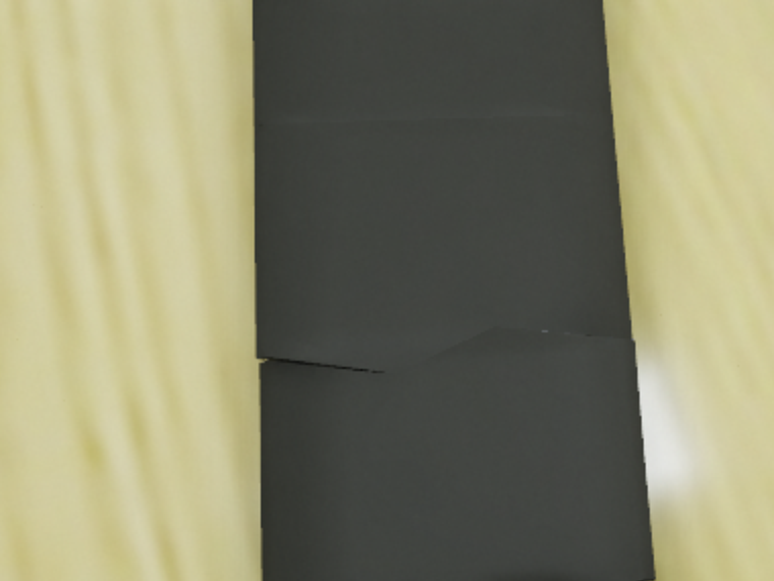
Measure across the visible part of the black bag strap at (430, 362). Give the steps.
Real size ≈ 3.7 cm
Endpoints: (258, 367), (637, 358)
Size in pixels = sqrt((637 - 258)^2 + (367 - 358)^2) = 379 px
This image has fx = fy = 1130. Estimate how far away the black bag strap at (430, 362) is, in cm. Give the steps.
Depth = focal length * real size / size in pixels = 1130 * 3.7 / 379 = 11.0 cm
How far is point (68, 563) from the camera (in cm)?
11.7
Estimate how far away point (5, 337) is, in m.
0.121
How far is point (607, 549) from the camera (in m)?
0.107
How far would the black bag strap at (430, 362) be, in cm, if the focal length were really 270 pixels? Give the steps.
Depth = focal length * real size / size in pixels = 270 * 3.7 / 379 = 2.6 cm
